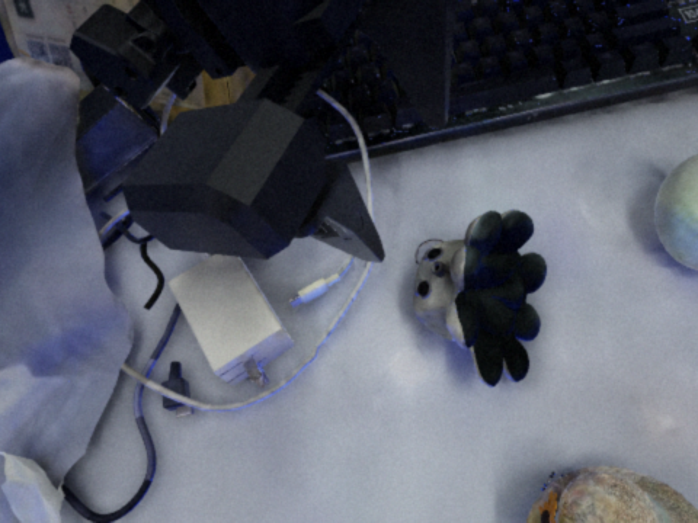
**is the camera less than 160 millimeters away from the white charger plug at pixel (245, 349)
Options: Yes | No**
No

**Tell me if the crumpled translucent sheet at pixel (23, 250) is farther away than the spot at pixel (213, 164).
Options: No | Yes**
Yes

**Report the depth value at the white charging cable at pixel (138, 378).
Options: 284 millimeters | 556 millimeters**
284 millimeters

